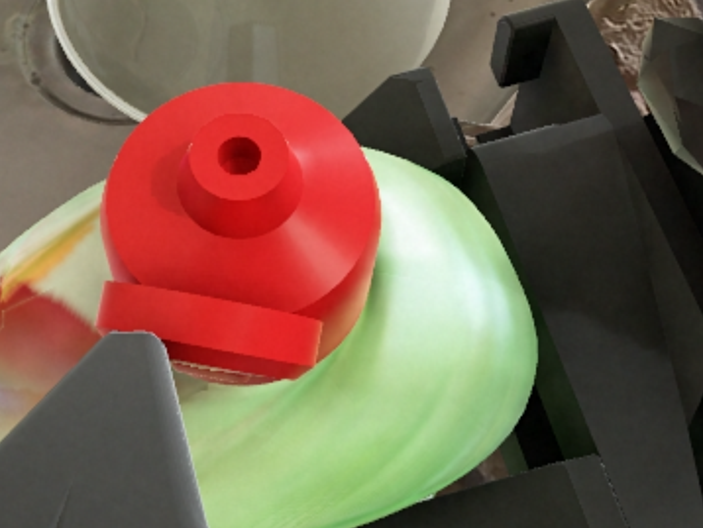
Q: farther from camera: the red bottle cap at column 215, row 275 or the point at column 535, row 258?
A: The point at column 535, row 258.
Q: Camera distance of the point at column 682, row 258?
A: 6.4 in.
Q: Please tell me the depth of the point at column 544, row 156 as seen from the camera.
A: 6.6 in.
Q: Compute the depth of the point at column 362, row 236 in camera coordinates.
A: 4.0 in.
Q: What's the range from the camera to the point at column 605, row 209?
A: 6.5 in.
Q: the camera and the point at column 525, row 32 more than 2.9 in apart? (Y/N)
A: Y.
